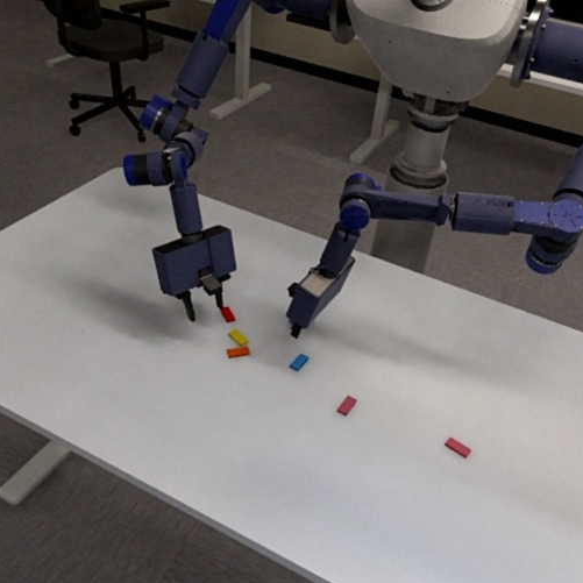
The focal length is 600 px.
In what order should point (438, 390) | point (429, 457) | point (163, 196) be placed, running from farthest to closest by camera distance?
1. point (163, 196)
2. point (438, 390)
3. point (429, 457)

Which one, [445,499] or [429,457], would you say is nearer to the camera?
[445,499]

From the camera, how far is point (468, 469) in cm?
101.5

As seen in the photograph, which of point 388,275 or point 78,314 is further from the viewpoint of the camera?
point 388,275

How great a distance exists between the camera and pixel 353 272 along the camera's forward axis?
1440mm

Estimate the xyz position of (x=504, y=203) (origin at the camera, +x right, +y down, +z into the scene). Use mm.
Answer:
(345, -142, 967)

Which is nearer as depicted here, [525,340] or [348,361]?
[348,361]

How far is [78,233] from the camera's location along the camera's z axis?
147.9 cm

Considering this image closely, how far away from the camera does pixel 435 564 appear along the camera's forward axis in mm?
875

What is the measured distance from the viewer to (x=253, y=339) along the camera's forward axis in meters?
1.232

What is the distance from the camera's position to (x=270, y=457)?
1.006 meters

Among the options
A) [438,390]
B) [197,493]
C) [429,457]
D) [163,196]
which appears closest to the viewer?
[197,493]

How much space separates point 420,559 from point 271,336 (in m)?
0.529

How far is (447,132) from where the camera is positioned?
149.7cm

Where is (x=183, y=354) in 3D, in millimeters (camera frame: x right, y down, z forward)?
(-211, 124, 1183)

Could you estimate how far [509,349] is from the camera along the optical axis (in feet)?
4.152

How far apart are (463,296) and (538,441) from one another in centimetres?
42.3

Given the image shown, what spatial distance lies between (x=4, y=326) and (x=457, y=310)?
0.959 metres

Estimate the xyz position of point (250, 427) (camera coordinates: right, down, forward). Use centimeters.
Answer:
(-7.1, 24.1, 105.3)

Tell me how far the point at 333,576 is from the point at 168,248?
616mm

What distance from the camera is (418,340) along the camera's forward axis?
1.267 metres

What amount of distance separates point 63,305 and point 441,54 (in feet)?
2.979

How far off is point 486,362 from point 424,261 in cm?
53.1
